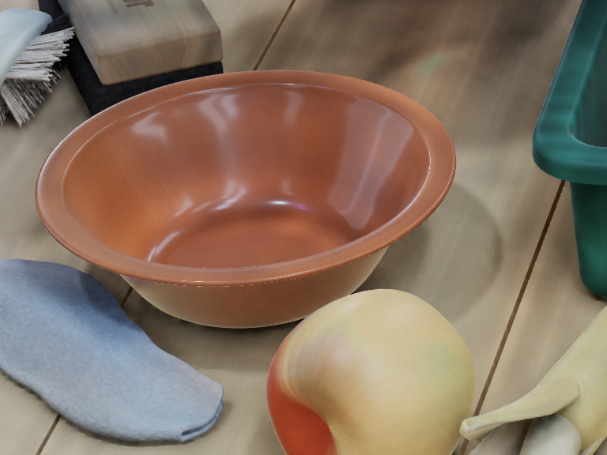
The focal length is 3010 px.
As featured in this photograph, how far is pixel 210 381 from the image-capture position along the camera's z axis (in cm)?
111.2

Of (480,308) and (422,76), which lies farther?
(422,76)

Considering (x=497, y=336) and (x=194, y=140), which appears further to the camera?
(x=194, y=140)

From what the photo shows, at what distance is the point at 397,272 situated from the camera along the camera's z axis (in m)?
1.19

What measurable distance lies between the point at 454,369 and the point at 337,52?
342mm

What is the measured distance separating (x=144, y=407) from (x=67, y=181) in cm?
11.8

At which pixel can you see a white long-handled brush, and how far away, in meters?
[12,39], 1.315 meters

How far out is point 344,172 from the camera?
1.22 meters

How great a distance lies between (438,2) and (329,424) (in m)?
0.39

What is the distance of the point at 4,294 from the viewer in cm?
117.1

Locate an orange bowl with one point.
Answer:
(225, 172)

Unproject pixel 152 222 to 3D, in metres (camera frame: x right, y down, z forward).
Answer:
(-0.061, -0.002, 1.213)

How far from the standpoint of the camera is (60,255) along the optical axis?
121.8 cm

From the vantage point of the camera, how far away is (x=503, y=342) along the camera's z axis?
3.750 feet

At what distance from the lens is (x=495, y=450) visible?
3.429 feet

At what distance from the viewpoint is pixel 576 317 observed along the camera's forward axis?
3.764 ft

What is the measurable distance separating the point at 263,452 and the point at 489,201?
0.19 meters

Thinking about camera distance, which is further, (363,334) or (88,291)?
(88,291)

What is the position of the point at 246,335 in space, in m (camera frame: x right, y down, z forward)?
(-0.022, 0.041, 1.156)
